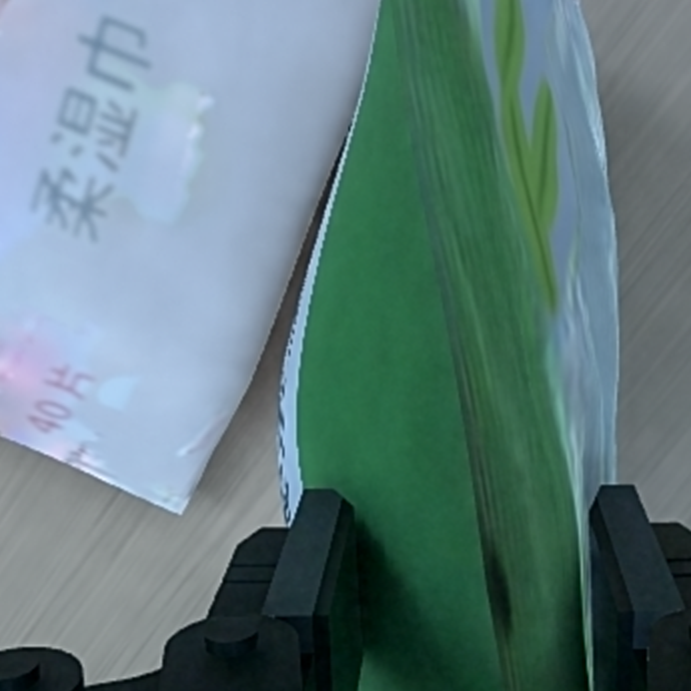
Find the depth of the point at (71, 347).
Close to 27.7 cm.
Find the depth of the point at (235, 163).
Close to 26.6 cm.
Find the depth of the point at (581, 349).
Close to 14.1 cm.
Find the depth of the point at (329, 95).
Close to 26.5 cm.
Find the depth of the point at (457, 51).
Close to 12.6 cm.
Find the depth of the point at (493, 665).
Close to 11.5 cm.
